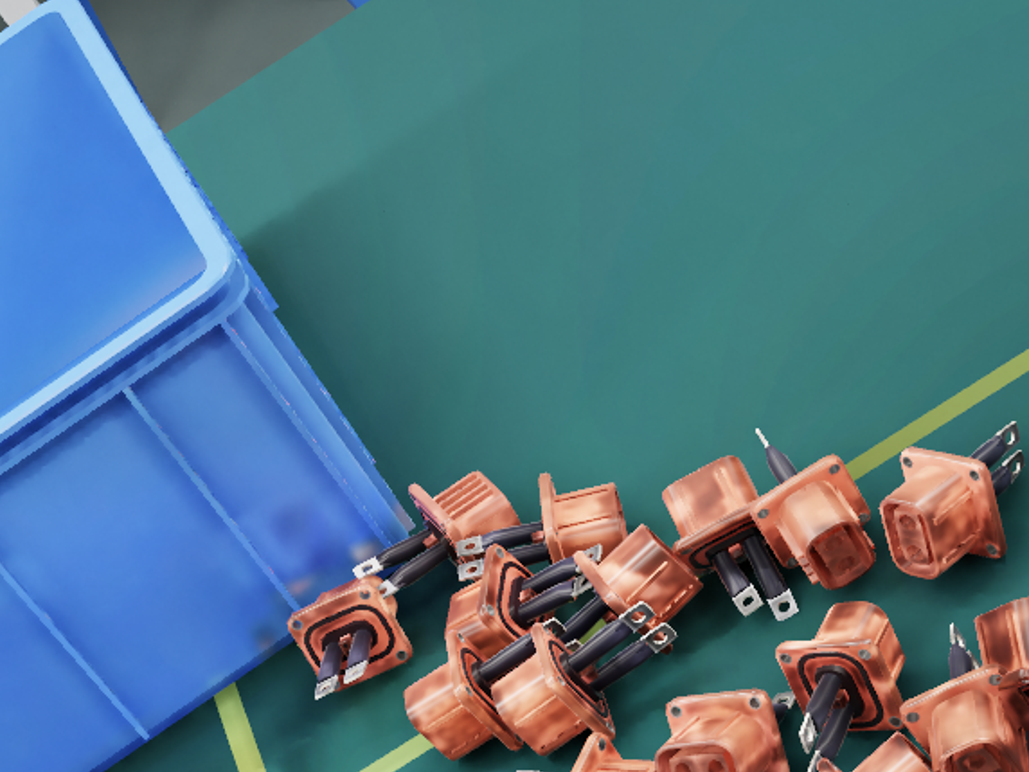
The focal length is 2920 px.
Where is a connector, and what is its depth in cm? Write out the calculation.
Location: (450, 519)
Edge pixels: (412, 485), (442, 561)
Size in the image = √((442 − 412)² + (561 − 485)²) = 82 px
Physical size ≈ 3.4 cm
Distance from the camera = focal length × physical size ÷ size in the image = 2920 × 3.4 ÷ 82 = 121.1 cm
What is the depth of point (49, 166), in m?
1.378
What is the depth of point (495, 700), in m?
1.062
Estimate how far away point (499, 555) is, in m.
1.121
